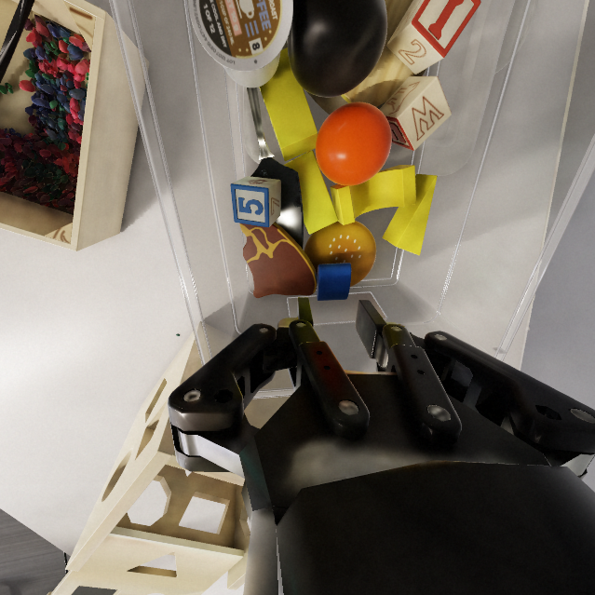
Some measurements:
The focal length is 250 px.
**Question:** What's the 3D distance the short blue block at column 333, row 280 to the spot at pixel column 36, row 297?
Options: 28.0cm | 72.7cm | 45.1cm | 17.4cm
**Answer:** 28.0cm

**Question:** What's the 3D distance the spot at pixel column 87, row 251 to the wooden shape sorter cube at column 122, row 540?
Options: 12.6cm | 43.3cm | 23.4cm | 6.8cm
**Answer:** 23.4cm

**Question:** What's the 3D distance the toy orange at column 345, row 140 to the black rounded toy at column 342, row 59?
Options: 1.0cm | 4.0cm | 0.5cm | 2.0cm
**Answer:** 4.0cm

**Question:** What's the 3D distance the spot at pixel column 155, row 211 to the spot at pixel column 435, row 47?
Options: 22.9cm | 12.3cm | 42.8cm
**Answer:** 22.9cm

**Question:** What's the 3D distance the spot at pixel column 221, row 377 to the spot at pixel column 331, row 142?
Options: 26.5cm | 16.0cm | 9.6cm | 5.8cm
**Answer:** 16.0cm

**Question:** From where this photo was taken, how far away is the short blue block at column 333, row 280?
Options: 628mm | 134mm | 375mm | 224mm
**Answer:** 224mm

